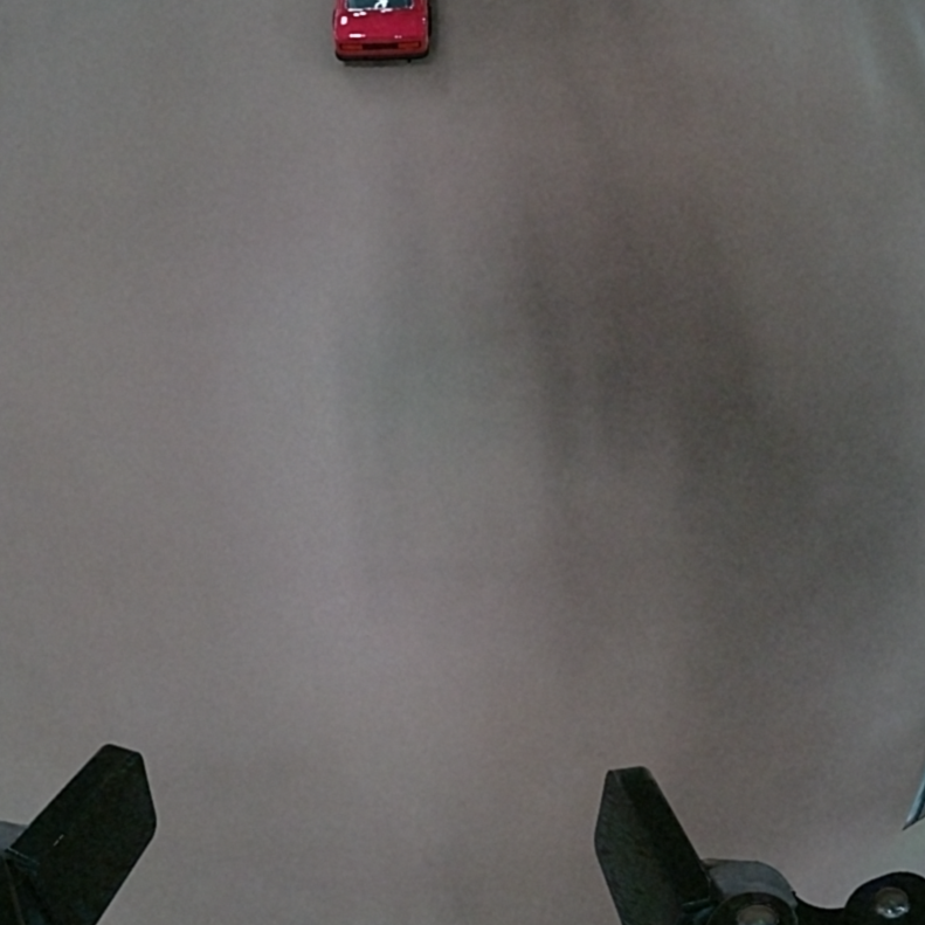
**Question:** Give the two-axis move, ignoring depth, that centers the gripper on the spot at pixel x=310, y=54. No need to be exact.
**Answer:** left 5 centimeters, then up 25 centimeters

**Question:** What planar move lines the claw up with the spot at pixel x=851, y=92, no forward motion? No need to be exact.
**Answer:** right 27 centimeters, then up 26 centimeters

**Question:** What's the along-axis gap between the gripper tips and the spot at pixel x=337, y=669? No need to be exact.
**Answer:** 16 centimeters

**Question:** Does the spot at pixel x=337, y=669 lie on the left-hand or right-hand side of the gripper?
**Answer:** left

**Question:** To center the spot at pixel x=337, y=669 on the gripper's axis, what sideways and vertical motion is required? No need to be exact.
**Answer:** left 3 centimeters, then down 6 centimeters

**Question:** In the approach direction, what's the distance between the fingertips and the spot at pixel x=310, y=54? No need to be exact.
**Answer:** 15 centimeters

